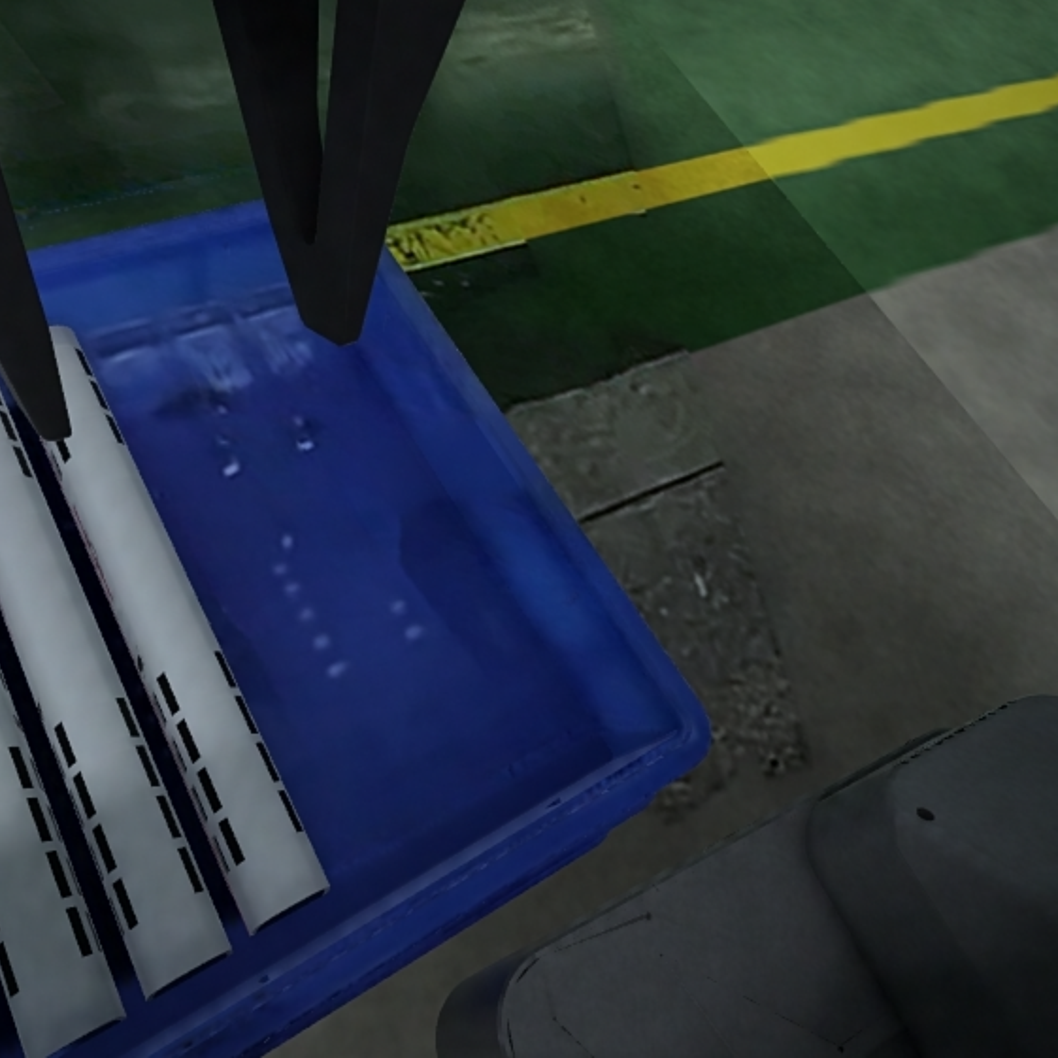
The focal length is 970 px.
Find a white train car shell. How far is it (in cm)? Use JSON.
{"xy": [264, 883], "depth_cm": 37.0}
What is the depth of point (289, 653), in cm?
45.9
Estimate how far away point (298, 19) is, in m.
0.143
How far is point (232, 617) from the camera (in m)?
0.462
